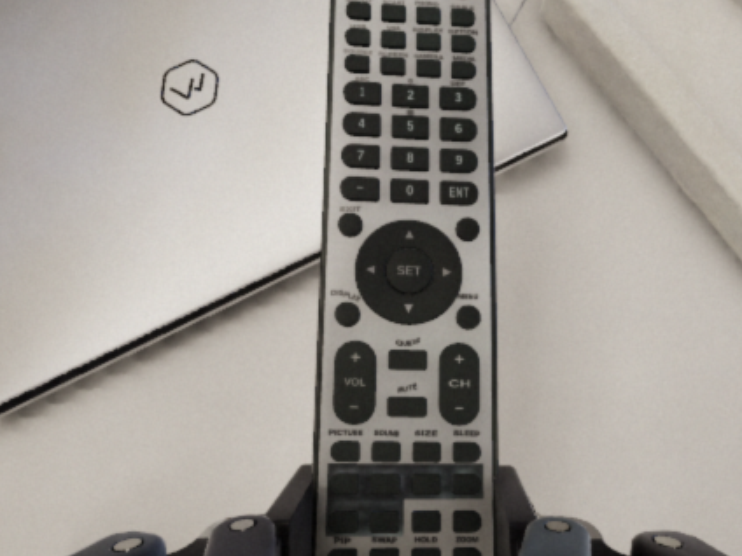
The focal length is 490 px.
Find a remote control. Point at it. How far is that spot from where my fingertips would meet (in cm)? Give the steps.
Where the fingertips would meet: at (408, 500), depth ~ 14.2 cm
Remote control: at (413, 385), depth ~ 13.2 cm
Ahead = object depth - fingertip depth = 13.2 - 14.2 = -1.0 cm
Right of the fingertips ~ 0.2 cm
Down from the fingertips ~ -3.4 cm
Distance = sqrt(ahead**2 + right**2 + down**2) = sqrt((-1.0)**2 + 0.2**2 + (-3.4)**2) = 3.5 cm
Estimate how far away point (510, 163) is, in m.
0.27
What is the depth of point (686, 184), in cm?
27.6
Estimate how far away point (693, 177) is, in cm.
26.8
